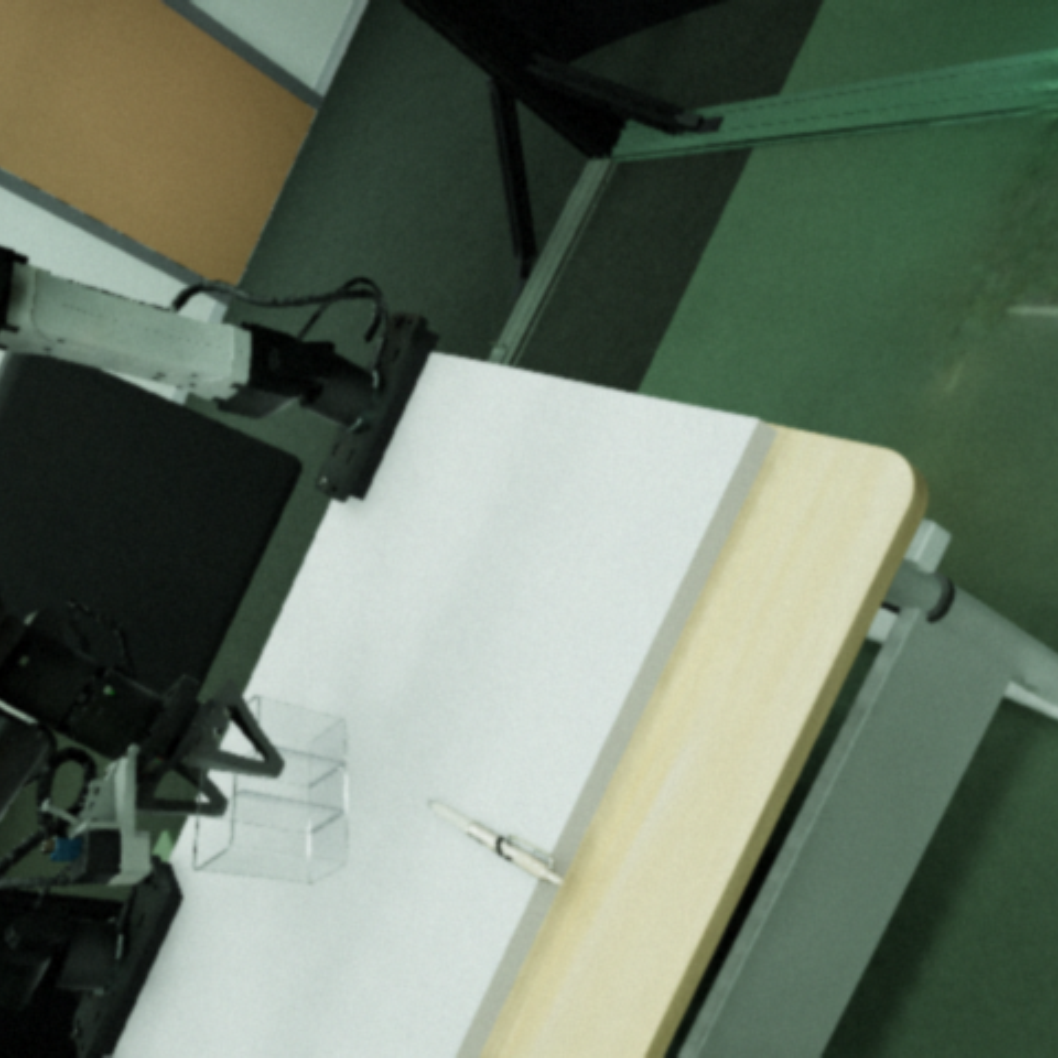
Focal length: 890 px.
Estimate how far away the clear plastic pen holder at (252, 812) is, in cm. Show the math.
True size ≈ 13.6 cm
Opposite edges: (268, 879), (284, 703)
Size in pixels = sqrt((284 - 268)^2 + (879 - 703)^2) = 177 px
Distance = focal length * true size / size in pixels = 890 * 13.6 / 177 = 68.4 cm
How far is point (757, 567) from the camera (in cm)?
51.4
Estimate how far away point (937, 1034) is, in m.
0.92
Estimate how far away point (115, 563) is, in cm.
130.4
